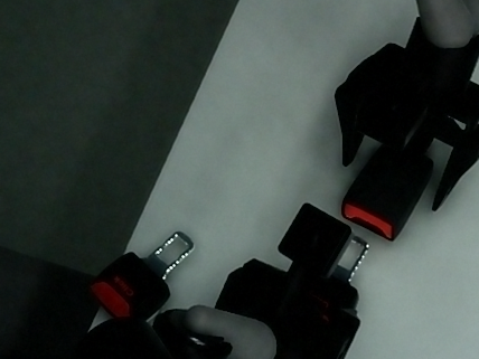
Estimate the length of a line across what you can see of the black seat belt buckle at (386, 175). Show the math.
Physical size ≈ 5.1 cm
Edges: (366, 164), (421, 195)
Size in the image = √((421 - 366)² + (195 - 164)²) = 63 px
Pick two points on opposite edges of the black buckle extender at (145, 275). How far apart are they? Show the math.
Physical size ≈ 9.0 cm
Edges: (109, 313), (186, 235)
Size in the image = √((186 - 109)² + (313 - 235)²) = 110 px
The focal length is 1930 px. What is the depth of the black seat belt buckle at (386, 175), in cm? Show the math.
Depth = focal length · physical size / size in the image = 1930 · 5.1 / 63 = 156.2 cm
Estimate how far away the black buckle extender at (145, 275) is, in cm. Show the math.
Depth = focal length · physical size / size in the image = 1930 · 9.0 / 110 = 157.9 cm
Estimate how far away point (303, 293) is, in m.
1.453
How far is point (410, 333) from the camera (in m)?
1.536
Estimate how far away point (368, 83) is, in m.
1.541
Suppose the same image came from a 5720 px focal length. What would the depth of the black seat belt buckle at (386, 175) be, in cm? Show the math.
Depth = focal length · physical size / size in the image = 5720 · 5.1 / 63 = 463.0 cm
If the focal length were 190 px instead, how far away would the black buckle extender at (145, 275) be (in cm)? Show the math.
Depth = focal length · physical size / size in the image = 190 · 9.0 / 110 = 15.5 cm
